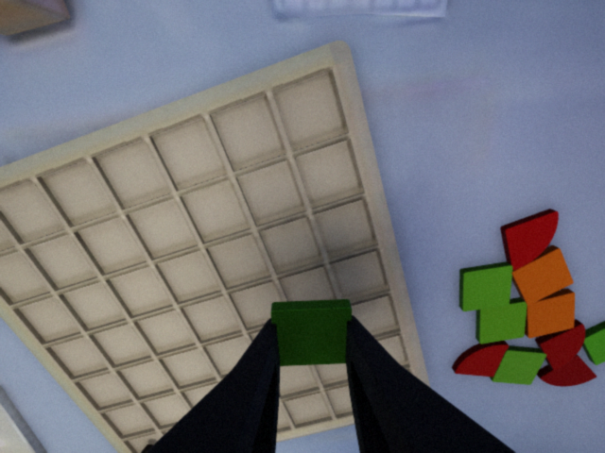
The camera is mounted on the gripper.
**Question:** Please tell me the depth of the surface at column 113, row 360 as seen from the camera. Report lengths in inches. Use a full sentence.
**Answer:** The surface at column 113, row 360 sits 7.2 inches from the camera.

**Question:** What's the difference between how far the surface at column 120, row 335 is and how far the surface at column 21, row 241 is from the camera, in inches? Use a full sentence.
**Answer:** The depth of the surface at column 120, row 335 exceeds that of the surface at column 21, row 241 by 0.9 inches.

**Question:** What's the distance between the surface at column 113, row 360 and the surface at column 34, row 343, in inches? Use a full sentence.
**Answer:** The vector from the surface at column 113, row 360 to the surface at column 34, row 343 has a length of 1.7 inches.

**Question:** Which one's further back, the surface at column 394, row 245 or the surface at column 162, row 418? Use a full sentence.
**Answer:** Given the surface at column 394, row 245 and the surface at column 162, row 418, the farther one from the lens is the surface at column 162, row 418.

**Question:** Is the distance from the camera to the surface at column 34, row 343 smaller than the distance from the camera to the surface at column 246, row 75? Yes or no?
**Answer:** No.

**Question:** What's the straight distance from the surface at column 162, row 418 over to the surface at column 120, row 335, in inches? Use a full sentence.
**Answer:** Going straight from the surface at column 162, row 418 to the surface at column 120, row 335 covers 2.8 inches.

